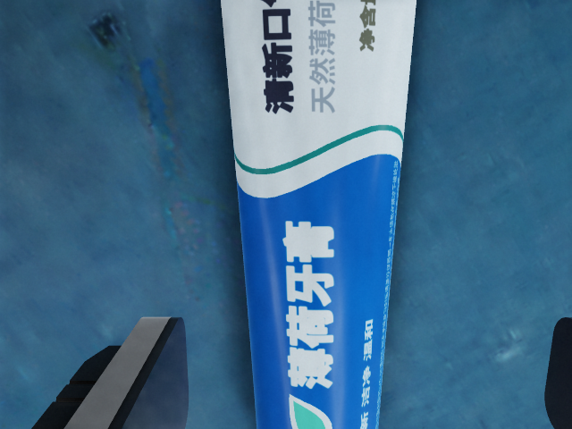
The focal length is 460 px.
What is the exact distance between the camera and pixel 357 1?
0.398 ft

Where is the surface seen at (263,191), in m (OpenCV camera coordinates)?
(-0.006, -0.006, 0.124)

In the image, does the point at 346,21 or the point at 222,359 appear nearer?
the point at 346,21

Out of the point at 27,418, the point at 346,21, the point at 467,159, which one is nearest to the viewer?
the point at 346,21

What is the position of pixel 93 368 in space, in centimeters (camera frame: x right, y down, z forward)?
(-3.0, 2.4, 7.2)

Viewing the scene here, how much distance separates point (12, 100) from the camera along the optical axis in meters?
0.141

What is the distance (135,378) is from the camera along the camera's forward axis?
63mm

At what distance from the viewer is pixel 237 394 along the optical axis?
0.165 m

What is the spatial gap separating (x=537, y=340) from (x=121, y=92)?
0.160m

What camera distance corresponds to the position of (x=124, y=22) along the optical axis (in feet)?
0.447

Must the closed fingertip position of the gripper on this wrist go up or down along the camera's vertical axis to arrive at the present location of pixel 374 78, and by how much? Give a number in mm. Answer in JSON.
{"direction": "up", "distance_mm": 64}

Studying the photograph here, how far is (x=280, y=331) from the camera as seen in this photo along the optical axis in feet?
0.413

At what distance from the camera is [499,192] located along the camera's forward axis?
0.148 meters

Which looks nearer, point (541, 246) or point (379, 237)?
point (379, 237)

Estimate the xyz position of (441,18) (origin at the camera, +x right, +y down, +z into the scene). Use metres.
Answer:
(0.046, -0.058, 0.136)

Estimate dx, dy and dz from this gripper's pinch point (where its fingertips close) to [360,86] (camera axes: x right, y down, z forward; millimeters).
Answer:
(4, -61, 35)

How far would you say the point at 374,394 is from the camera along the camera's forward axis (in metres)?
0.133

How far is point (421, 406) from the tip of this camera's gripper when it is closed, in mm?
95

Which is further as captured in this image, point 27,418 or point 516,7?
point 27,418

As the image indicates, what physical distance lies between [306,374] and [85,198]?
8.8 centimetres

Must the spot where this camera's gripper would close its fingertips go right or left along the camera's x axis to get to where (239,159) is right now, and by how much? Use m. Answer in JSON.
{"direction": "left", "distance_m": 0.028}

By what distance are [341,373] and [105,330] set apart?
0.084m

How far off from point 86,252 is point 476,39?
0.139m

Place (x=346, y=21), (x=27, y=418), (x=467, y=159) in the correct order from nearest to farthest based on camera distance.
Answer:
1. (x=346, y=21)
2. (x=467, y=159)
3. (x=27, y=418)

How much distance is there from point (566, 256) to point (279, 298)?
0.099m

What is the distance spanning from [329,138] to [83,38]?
3.13 inches

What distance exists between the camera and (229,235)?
15.1 centimetres
